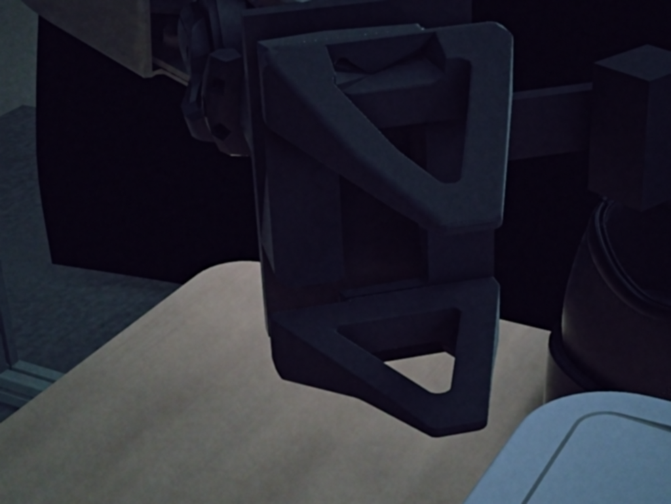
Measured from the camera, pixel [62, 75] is 79 inches away.
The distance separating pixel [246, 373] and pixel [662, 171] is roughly 11 inches.
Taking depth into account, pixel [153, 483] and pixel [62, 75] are 60 inches apart.
